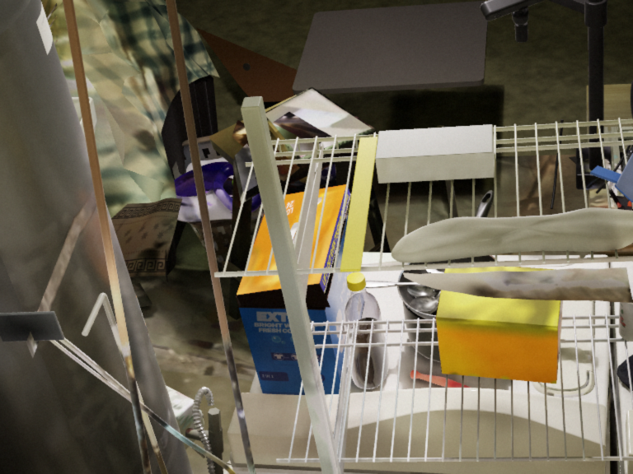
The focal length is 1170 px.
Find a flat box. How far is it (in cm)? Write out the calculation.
Pixel: (447, 155)
Edges: (375, 157), (494, 150)
Size in pixels = √((494 − 375)² + (157 − 150)²) = 119 px
Real size ≈ 16.0 cm
Depth = focal length × real size / size in pixels = 1170 × 16.0 / 119 = 157.3 cm
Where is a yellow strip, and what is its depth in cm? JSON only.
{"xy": [359, 202], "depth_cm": 157.5}
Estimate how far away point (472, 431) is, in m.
2.003
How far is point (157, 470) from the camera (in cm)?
209.9
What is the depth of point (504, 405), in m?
1.977
